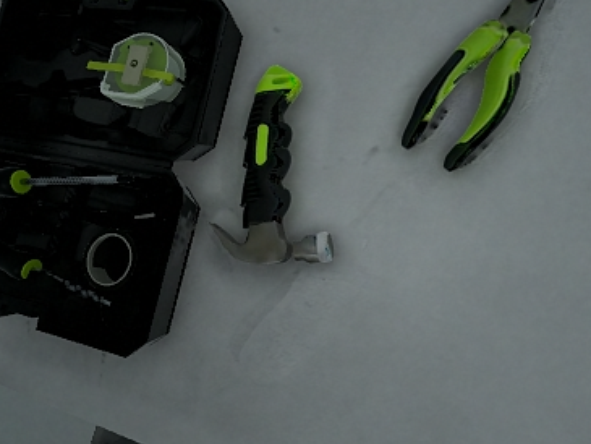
[request] How far off is the tape measure at pixel x=138, y=62 from whoever took this picture?
[reply] 35.1 cm
[request] does the surface at x=151, y=242 exceed 49 cm in distance from the camera
[reply] no
[request] Compute the depth of the surface at x=112, y=149 in camera coordinates.
[reply] 36.1 cm
